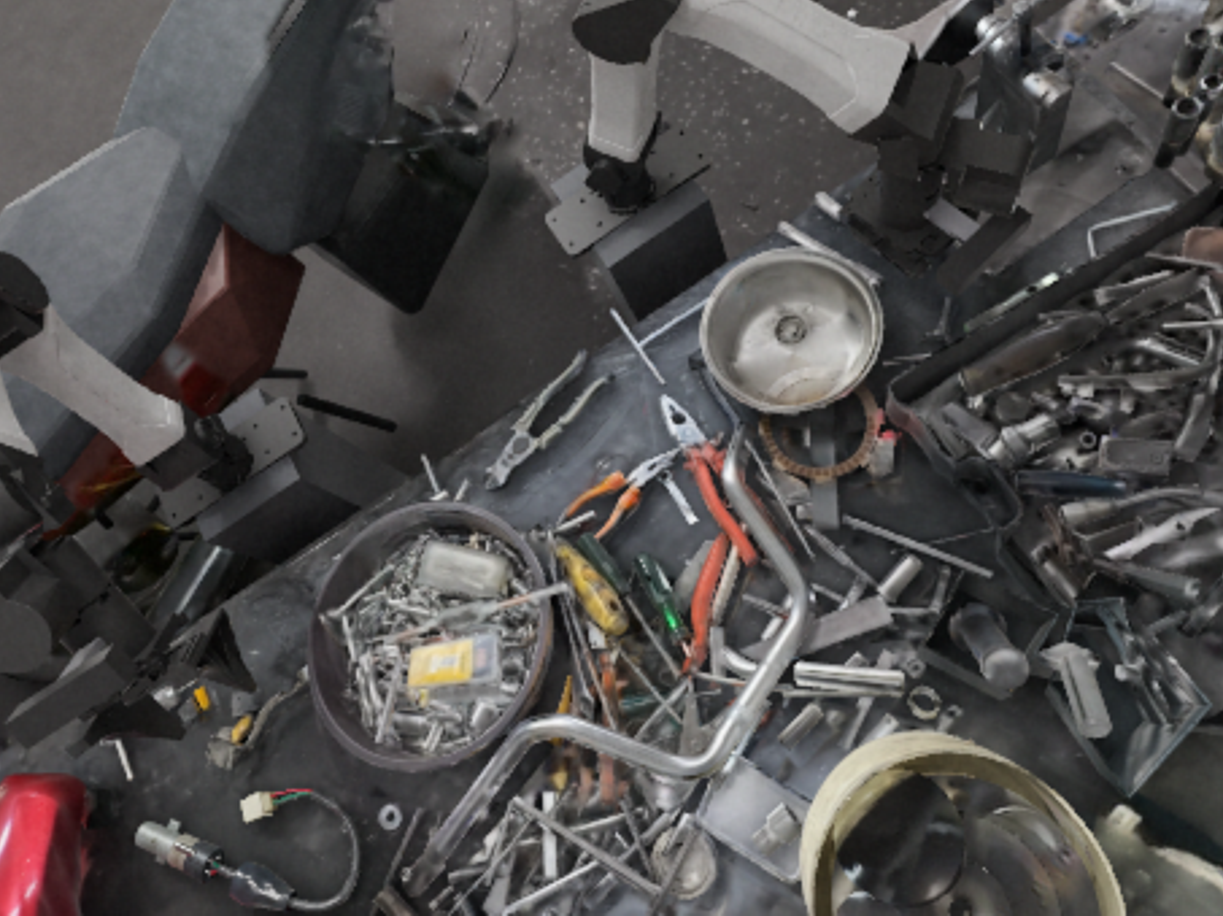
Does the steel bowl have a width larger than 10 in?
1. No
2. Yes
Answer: 1
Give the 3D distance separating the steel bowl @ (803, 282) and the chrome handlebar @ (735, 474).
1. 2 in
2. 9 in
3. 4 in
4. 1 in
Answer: 2
